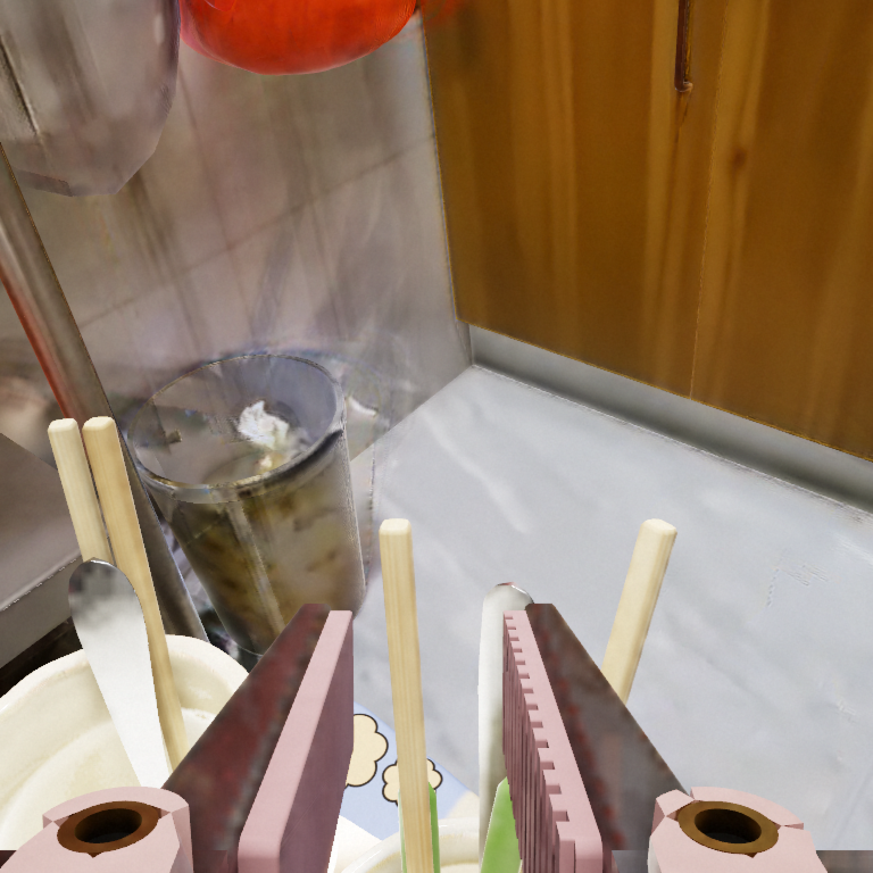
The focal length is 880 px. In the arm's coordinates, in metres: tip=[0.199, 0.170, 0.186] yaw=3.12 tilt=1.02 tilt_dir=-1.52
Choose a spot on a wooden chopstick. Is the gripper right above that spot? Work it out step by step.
Wooden chopstick: pixel (400, 623)
Going straight down, the gripper lands: below the image
Offset right in the image ~ -0.011 m
Offset up in the image ~ 0.046 m
Image right, in the arm's axes = (cos(yaw), sin(yaw)) = (cos(3.12), sin(3.12)) = (-1.000, 0.022)
Image up, in the arm's axes = (-sin(yaw), cos(yaw)) = (-0.022, -1.000)
Move = offset right * image right + offset up * image up = -0.011 * (-1.000, 0.022) + 0.046 * (-0.022, -1.000) = (0.010, -0.046) m
New position = tip + move = (0.199, 0.170) + (0.010, -0.046) = (0.209, 0.124) m
Distance to move = sqrt(0.010**2 + (-0.046)**2) = 0.047 m
Lined up (within 0.02 m)? 0.047 >= 0.02, so no
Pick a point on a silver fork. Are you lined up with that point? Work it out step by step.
Silver fork: pixel (121, 620)
Going straight down, the gripper lands: below the image
Offset right in the image ~ -0.088 m
Offset up in the image ~ 0.075 m
Image right, in the arm's axes = (cos(yaw), sin(yaw)) = (cos(3.12), sin(3.12)) = (-1.000, 0.022)
Image up, in the arm's axes = (-sin(yaw), cos(yaw)) = (-0.022, -1.000)
Move = offset right * image right + offset up * image up = -0.088 * (-1.000, 0.022) + 0.075 * (-0.022, -1.000) = (0.086, -0.077) m
New position = tip + move = (0.199, 0.170) + (0.086, -0.077) = (0.285, 0.093) m
Distance to move = sqrt(0.086**2 + (-0.077)**2) = 0.115 m
Lined up (within 0.02 m)? 0.115 >= 0.02, so no
